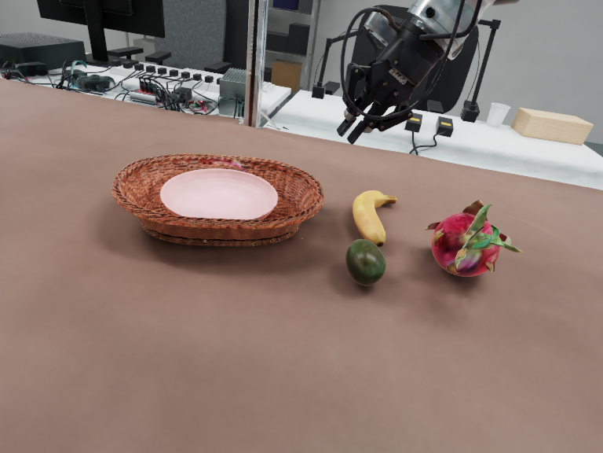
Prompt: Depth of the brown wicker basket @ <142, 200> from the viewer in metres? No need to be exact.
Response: 0.63

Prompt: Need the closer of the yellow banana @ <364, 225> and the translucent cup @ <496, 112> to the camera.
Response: yellow banana

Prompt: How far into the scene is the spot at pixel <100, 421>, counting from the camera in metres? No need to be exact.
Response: 0.34

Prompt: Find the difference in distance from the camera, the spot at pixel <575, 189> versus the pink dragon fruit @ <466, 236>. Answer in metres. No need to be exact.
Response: 0.49

